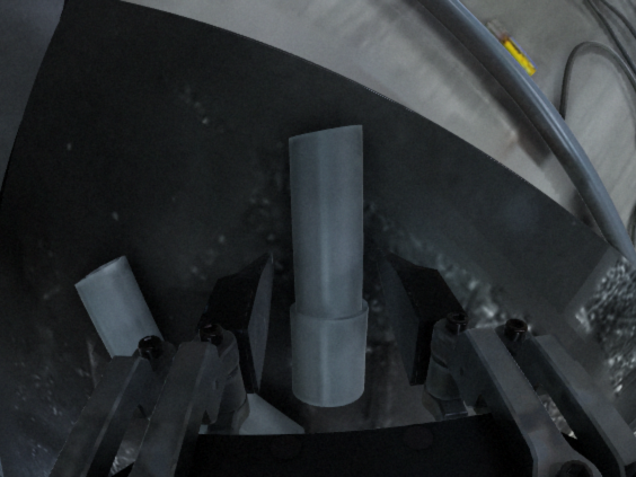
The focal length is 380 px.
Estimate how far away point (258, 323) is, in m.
0.098
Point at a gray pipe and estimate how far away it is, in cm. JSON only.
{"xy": [336, 167], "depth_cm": 12.0}
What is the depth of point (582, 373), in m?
0.051
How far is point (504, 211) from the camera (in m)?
0.148
